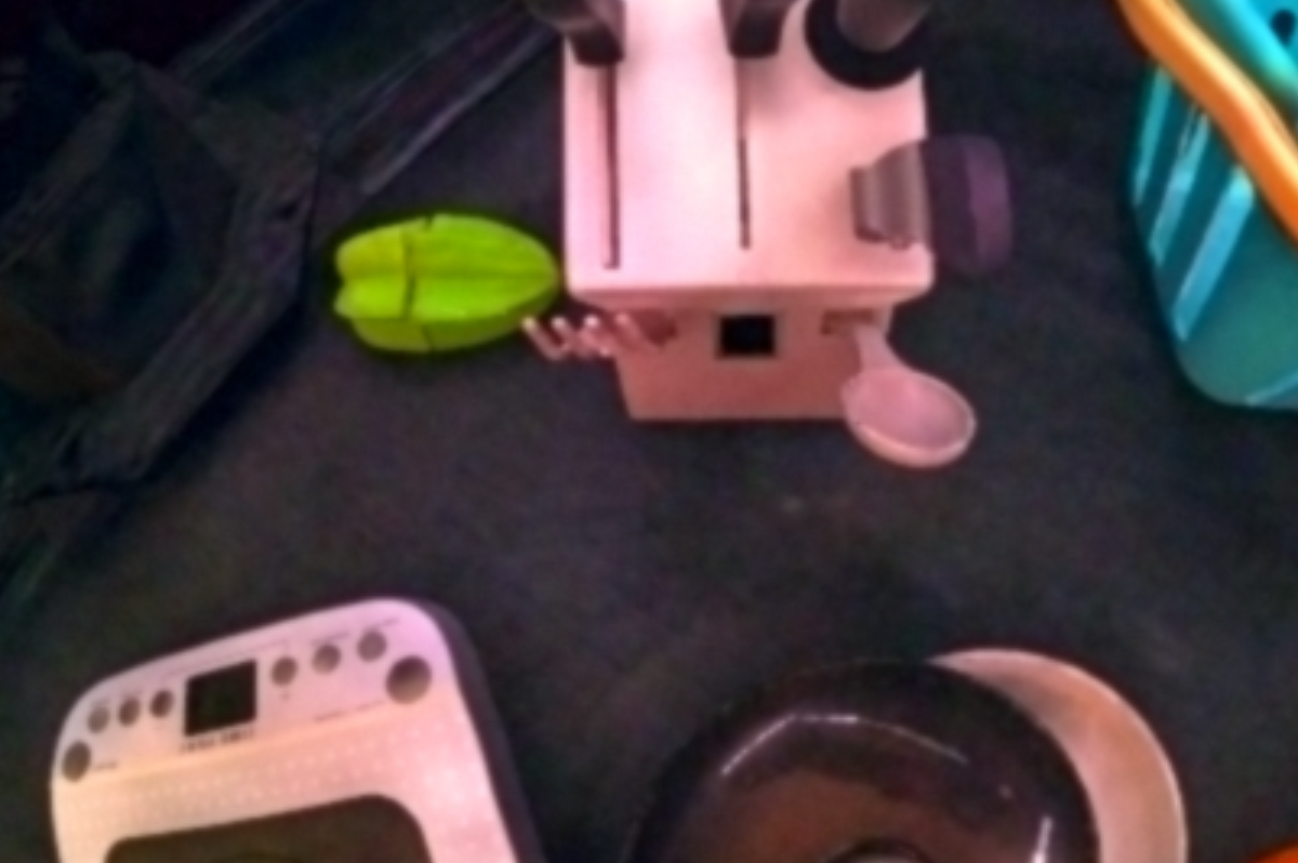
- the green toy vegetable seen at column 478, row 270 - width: 0.048 m
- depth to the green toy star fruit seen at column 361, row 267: 0.240 m
